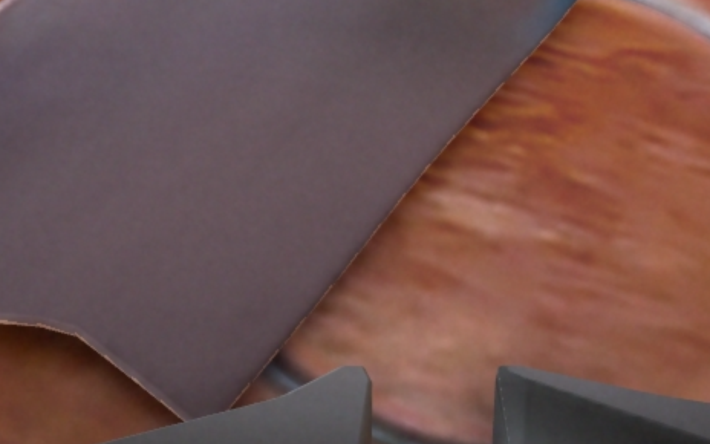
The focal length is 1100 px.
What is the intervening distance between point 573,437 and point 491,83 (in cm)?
7.8

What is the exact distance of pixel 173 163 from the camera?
13.7 cm

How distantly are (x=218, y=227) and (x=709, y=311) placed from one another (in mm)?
60

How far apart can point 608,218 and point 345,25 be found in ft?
0.148

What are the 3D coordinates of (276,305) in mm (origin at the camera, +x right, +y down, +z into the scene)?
(-9, 10, 130)

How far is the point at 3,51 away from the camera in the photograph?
150 mm

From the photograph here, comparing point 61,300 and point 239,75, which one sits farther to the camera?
point 239,75

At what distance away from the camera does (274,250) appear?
0.437ft

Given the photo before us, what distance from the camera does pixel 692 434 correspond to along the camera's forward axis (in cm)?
6.2

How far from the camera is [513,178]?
0.147m

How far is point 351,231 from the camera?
13.7 cm

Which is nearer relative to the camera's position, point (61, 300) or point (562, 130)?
point (61, 300)

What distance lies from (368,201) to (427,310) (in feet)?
0.054

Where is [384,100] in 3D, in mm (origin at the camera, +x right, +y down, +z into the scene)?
(4, -16, 148)

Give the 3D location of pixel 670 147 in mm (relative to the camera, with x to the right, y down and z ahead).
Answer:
(43, -10, 150)

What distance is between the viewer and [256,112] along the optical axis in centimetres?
14.3

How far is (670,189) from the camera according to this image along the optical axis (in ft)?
0.479

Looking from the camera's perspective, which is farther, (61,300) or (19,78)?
(19,78)

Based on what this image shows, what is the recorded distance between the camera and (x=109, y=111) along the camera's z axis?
0.141 meters

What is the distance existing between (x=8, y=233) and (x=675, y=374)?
0.080 metres
